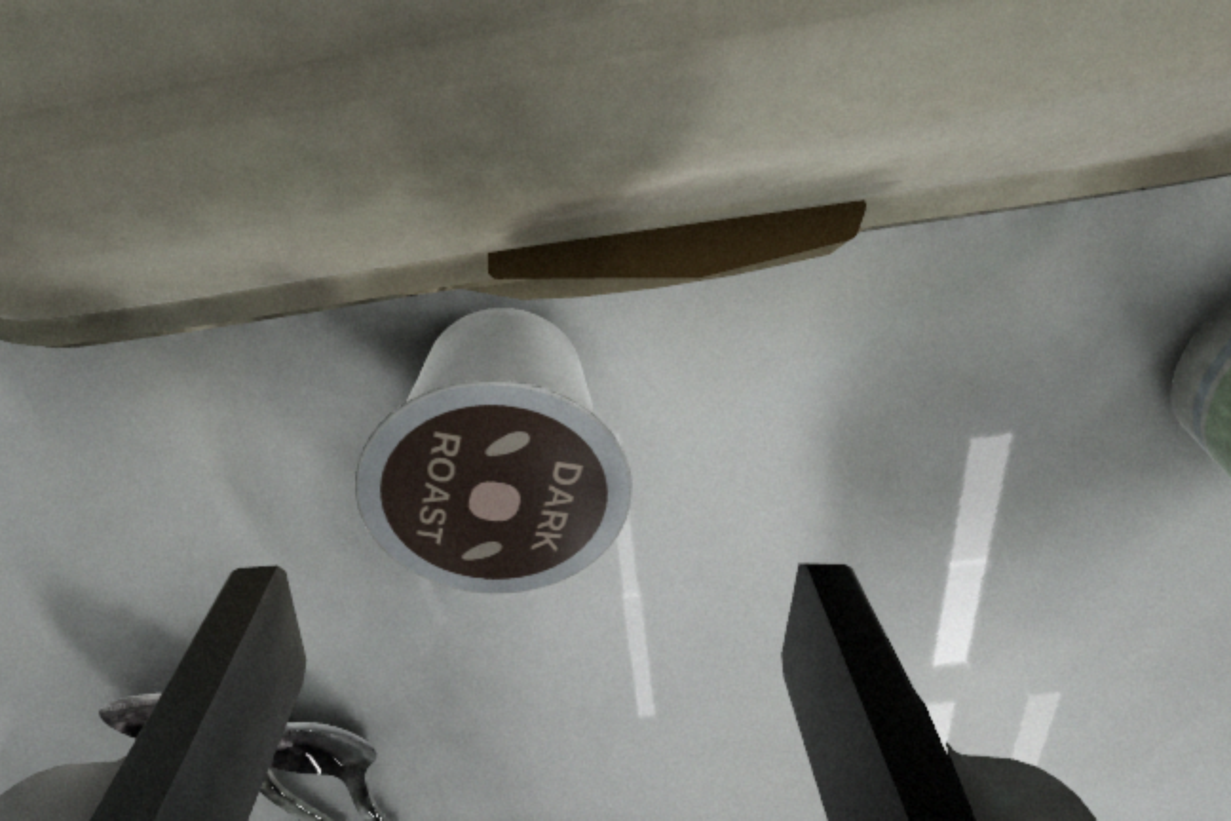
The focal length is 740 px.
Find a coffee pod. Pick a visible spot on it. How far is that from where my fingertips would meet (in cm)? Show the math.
Where the fingertips would meet: pixel (548, 579), depth ≈ 11.0 cm
Coffee pod: pixel (542, 510), depth ≈ 14.0 cm
Ahead = object depth − fingertip depth = 14.0 − 11.0 = 3.0 cm
Right of the fingertips ≈ -0.2 cm
Down from the fingertips ≈ -0.6 cm
Straight-line distance = √(ahead² + right² + down²) = √(3.0² + (-0.2)² + (-0.6)²) = 3.1 cm
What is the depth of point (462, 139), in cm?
7.3
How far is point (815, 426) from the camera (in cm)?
18.7
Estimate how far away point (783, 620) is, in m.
0.23
